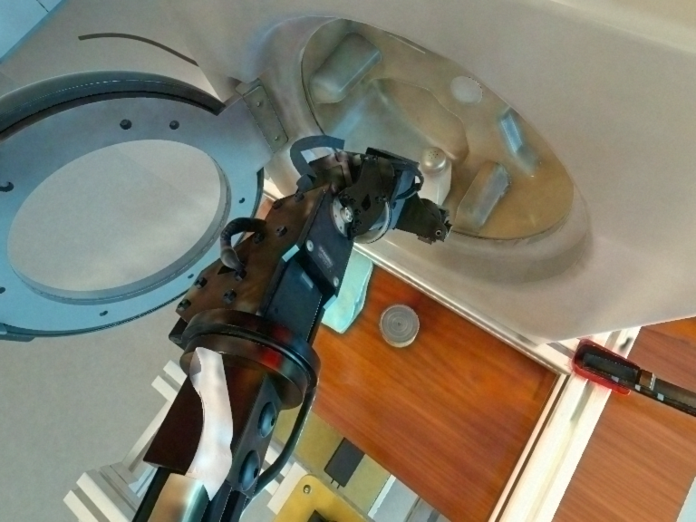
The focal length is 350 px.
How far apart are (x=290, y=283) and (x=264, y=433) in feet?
0.17

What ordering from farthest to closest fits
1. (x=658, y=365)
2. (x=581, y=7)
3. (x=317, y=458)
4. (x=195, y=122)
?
1. (x=317, y=458)
2. (x=658, y=365)
3. (x=195, y=122)
4. (x=581, y=7)

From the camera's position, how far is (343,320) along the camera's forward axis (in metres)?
0.46

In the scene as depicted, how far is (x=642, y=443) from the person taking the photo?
38.5 centimetres

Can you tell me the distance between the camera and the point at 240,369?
4.27 inches

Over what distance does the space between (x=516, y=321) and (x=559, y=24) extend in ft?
1.02

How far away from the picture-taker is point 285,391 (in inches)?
4.53

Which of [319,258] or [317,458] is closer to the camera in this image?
[319,258]

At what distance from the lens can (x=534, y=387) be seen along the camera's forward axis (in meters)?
0.42

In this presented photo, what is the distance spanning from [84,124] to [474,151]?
32.2 cm

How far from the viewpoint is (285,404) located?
0.12m

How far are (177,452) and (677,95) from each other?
0.571ft

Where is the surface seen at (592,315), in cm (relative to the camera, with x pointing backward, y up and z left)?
(-25.5, -3.9, -17.6)

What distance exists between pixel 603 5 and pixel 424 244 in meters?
0.30

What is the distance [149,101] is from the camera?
0.23 m

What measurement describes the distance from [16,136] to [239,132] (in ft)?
0.47

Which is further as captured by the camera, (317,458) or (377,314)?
(317,458)

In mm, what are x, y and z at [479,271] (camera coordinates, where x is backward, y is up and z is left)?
(-342, -10, -128)

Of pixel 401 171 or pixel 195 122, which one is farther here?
pixel 195 122

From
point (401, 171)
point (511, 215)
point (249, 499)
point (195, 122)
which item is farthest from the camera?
point (511, 215)

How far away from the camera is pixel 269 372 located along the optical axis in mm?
107

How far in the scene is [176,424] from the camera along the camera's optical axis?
0.10 meters

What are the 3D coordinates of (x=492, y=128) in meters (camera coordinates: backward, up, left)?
(-0.318, 0.119, -0.130)
